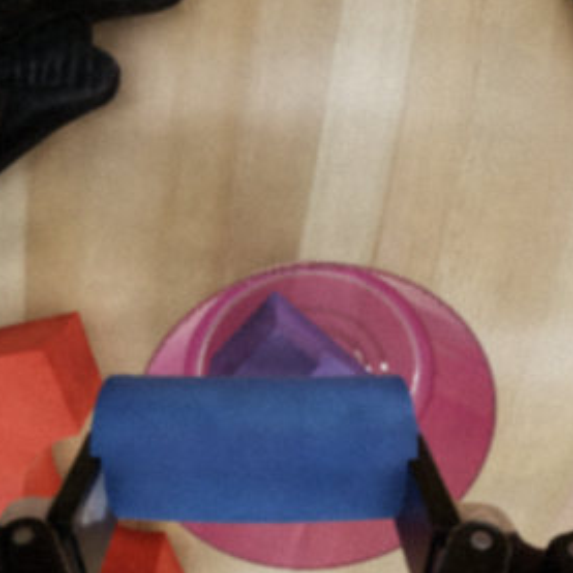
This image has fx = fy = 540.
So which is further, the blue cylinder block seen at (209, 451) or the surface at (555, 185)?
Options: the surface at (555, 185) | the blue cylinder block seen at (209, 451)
the surface at (555, 185)
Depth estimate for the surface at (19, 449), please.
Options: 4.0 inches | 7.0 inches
7.0 inches
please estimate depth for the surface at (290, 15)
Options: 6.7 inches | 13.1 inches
6.7 inches
